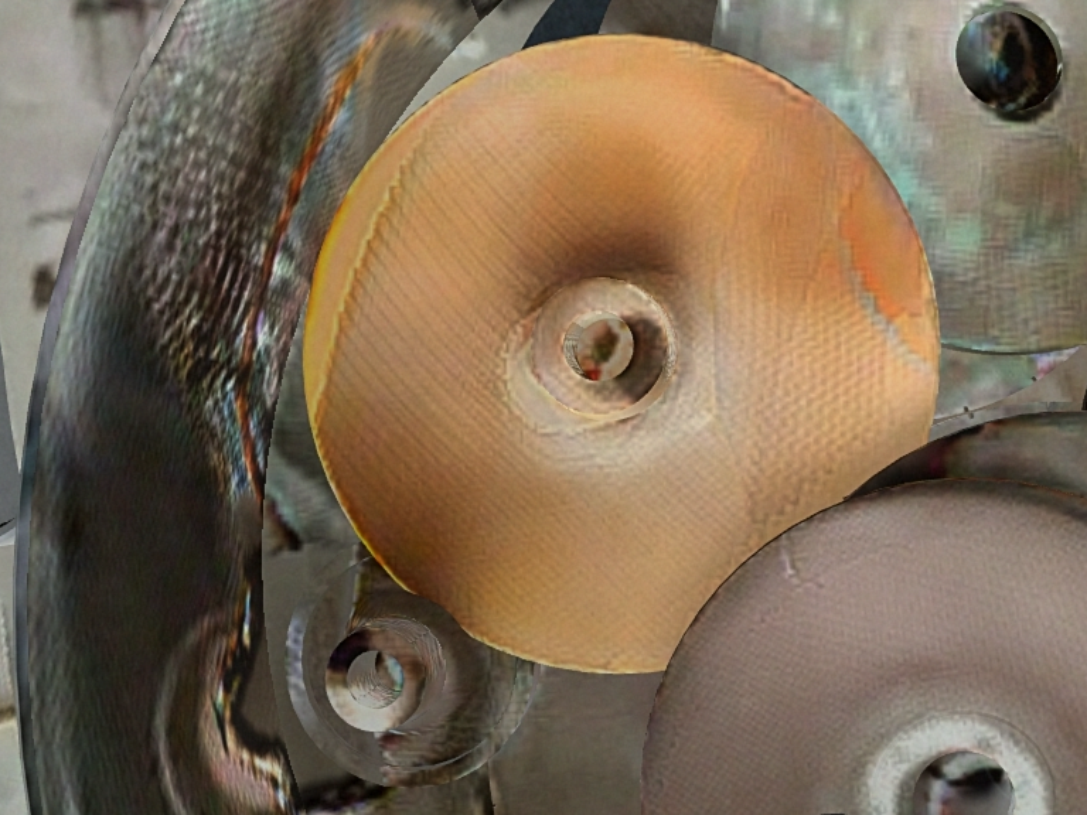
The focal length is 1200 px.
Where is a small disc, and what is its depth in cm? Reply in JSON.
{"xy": [397, 709], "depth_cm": 18.6}
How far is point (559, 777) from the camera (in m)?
0.215
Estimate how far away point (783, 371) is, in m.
0.194
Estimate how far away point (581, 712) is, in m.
0.216
